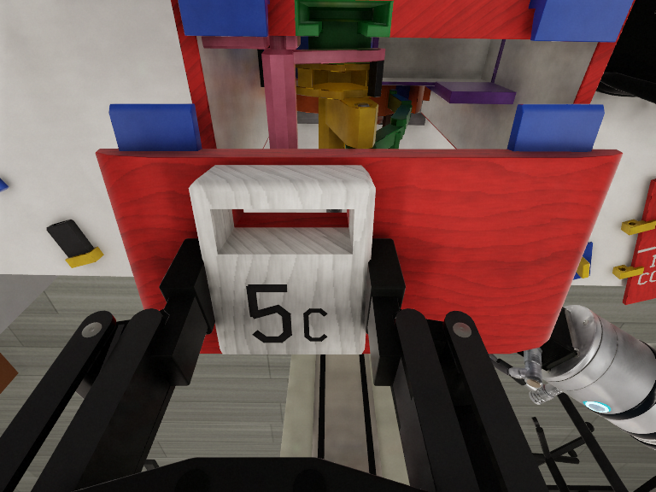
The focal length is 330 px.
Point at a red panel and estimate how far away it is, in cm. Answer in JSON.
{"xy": [517, 240], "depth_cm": 9.5}
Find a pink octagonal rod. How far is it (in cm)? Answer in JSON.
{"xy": [283, 69], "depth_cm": 12.3}
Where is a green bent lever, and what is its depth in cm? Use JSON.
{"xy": [399, 120], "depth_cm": 17.3}
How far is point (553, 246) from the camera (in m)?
0.097
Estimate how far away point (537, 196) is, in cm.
8.9
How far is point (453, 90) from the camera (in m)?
0.165
